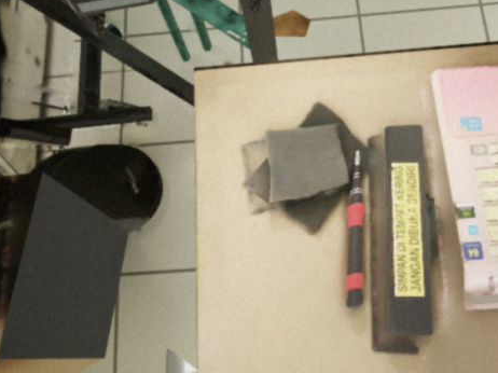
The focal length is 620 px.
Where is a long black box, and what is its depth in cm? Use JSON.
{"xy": [406, 192], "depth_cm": 61.3}
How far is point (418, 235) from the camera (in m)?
0.597
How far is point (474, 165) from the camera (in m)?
0.618
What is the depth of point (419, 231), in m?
0.599
